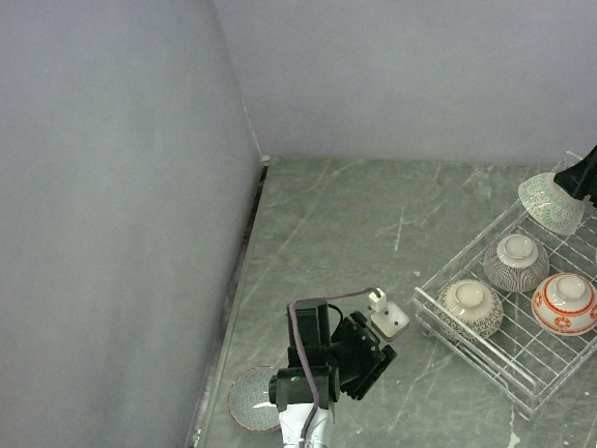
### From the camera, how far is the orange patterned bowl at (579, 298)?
Around 1.43 meters.

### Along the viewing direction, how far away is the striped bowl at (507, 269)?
Around 1.50 meters.

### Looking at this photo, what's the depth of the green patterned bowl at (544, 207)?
Around 1.40 meters.

